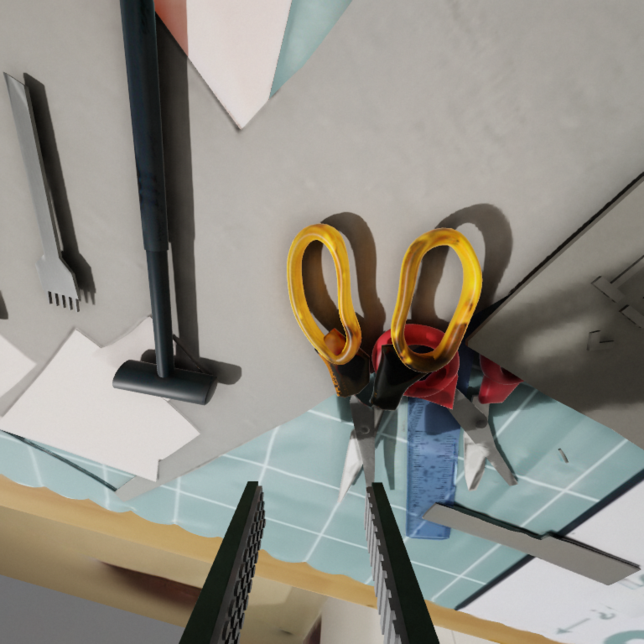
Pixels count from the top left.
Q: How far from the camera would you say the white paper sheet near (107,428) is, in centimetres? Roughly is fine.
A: The depth is 15 cm.
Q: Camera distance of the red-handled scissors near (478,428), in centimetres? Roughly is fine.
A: 12 cm or so.
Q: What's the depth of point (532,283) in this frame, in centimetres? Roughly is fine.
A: Its depth is about 8 cm.
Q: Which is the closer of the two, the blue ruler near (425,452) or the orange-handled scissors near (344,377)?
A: The closer one is the orange-handled scissors.
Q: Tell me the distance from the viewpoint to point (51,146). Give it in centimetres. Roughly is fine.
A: I'd estimate 9 cm.
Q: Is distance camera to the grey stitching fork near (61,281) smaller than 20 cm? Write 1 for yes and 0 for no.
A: 1
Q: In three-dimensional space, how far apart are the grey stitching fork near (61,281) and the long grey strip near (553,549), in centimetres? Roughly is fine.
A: I get 35 cm.
